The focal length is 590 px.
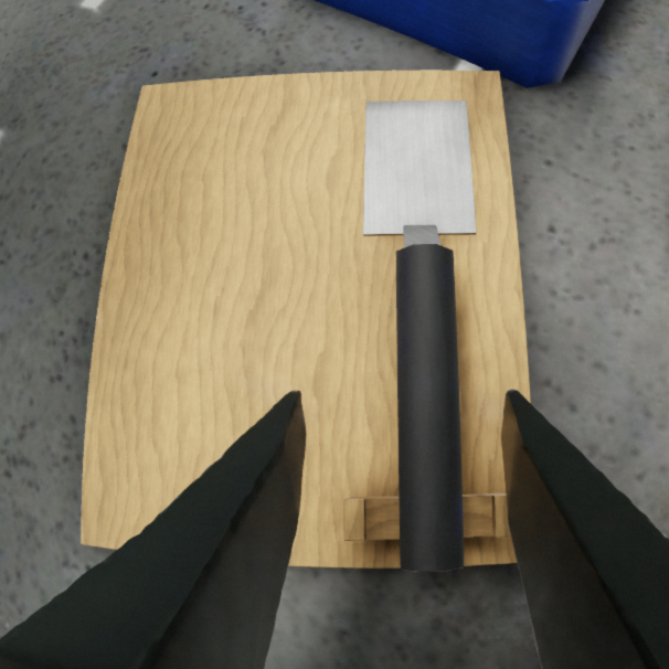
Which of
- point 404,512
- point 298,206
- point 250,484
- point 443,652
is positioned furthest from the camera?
point 298,206

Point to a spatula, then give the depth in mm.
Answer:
[424,180], 178 mm

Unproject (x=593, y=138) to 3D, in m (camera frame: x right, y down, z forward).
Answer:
(0.090, -0.068, 0.186)

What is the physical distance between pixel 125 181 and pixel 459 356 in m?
0.125

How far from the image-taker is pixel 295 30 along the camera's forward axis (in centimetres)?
21.1

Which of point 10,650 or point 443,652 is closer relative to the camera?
point 10,650

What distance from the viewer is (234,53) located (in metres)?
0.211

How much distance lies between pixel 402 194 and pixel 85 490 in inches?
5.23

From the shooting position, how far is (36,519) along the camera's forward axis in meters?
0.175

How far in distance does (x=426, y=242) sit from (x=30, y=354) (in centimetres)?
13.9

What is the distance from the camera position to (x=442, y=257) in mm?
138

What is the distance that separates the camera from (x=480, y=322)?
16.6 cm

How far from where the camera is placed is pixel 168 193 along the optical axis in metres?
0.188

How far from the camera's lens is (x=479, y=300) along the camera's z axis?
6.61 inches

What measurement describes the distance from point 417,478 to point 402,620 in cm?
6.0

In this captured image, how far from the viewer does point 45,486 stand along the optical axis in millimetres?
177

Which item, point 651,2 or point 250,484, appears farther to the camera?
point 651,2

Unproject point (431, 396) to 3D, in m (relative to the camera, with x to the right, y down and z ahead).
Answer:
(0.021, 0.014, 0.129)
